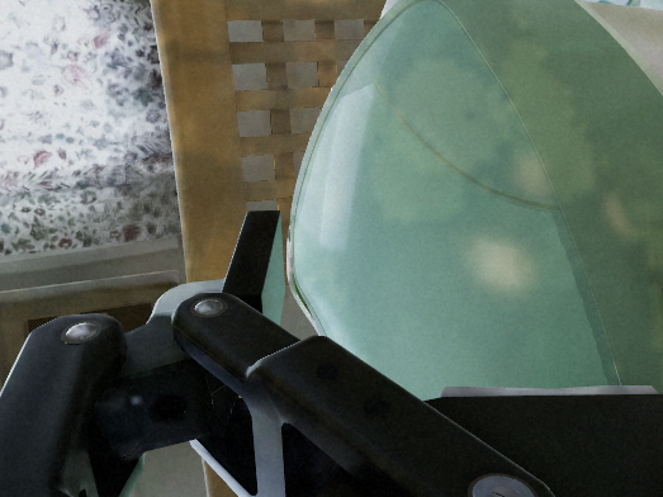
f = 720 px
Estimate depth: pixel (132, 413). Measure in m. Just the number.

0.112

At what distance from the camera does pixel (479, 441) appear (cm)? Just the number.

8.1

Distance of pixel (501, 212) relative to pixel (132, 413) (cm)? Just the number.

15.1

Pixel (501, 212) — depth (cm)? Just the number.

23.1

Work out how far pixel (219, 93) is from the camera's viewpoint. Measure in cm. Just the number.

92.4

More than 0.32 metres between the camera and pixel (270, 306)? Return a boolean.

False

